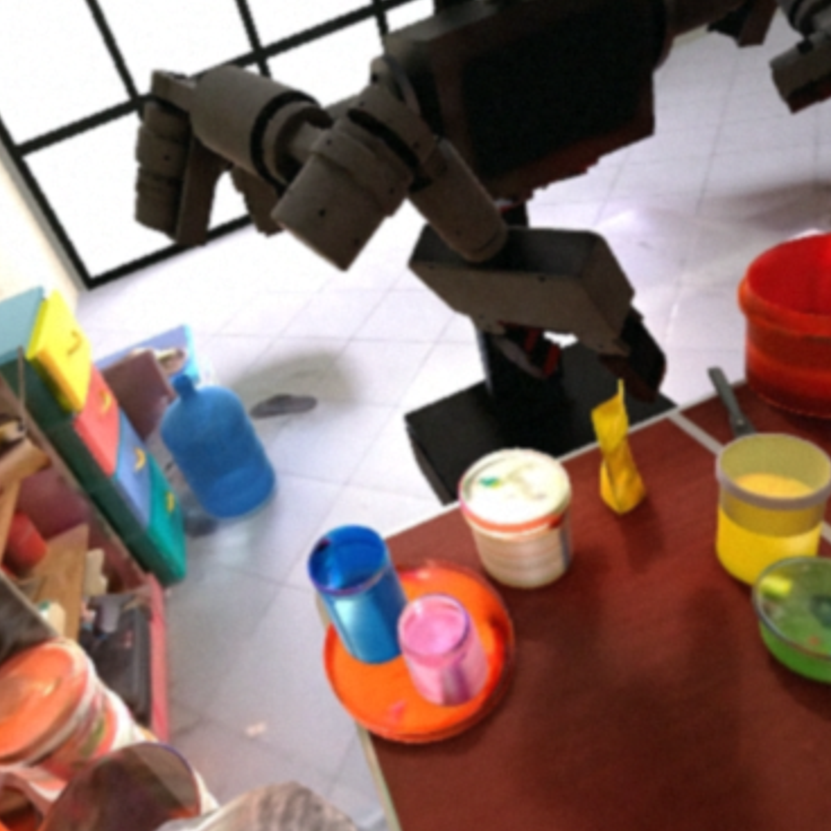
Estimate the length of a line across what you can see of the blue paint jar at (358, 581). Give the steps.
Real size ≈ 17.2 cm
Opposite edges: (333, 530), (396, 656)
Size in pixels = sqrt((396 - 333)^2 + (656 - 530)^2) = 141 px
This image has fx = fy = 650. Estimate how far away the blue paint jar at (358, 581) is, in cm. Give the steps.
Distance from the camera = focal length * real size / size in pixels = 650 * 17.2 / 141 = 79.3 cm
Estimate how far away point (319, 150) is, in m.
0.427
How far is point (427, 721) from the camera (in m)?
0.740
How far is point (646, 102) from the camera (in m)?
0.949
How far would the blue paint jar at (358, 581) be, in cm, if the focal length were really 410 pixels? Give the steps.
Distance from the camera = focal length * real size / size in pixels = 410 * 17.2 / 141 = 50.0 cm
